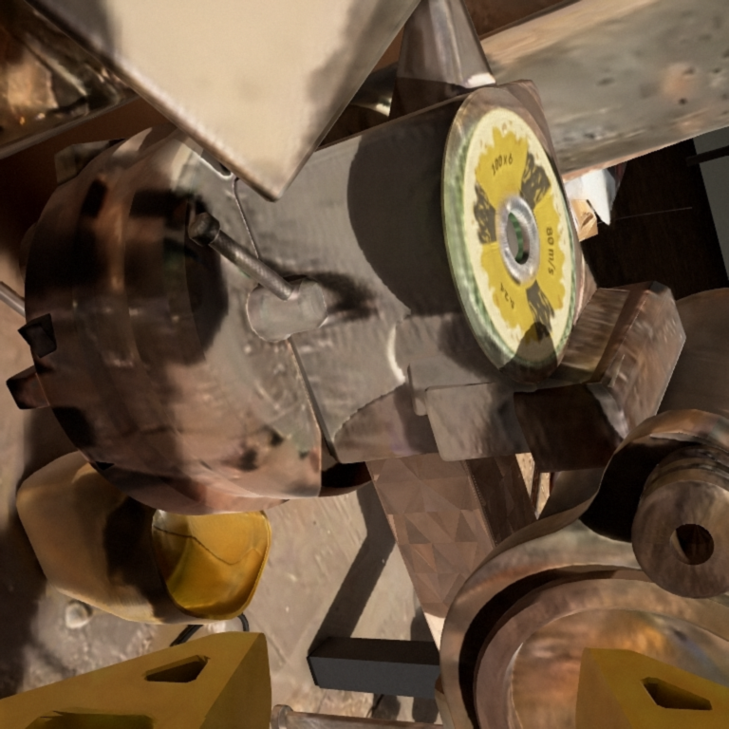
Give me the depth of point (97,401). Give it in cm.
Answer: 28.8 cm
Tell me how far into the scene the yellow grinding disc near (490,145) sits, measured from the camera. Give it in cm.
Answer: 21.9 cm
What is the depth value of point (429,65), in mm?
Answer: 257 mm
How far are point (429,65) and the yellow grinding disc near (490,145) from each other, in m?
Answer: 0.054 m
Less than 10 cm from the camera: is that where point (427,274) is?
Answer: no
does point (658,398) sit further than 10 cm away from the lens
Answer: yes
